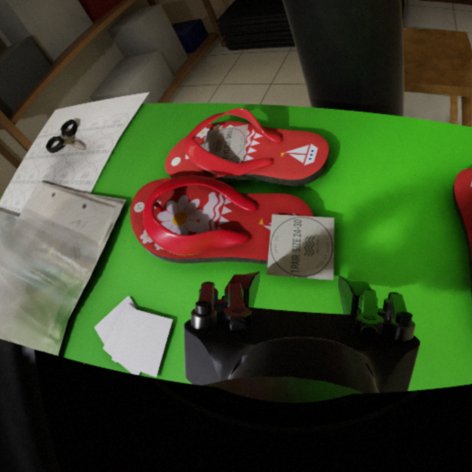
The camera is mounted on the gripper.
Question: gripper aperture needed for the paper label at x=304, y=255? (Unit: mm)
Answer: 48 millimetres

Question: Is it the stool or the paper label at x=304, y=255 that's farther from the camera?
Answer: the stool

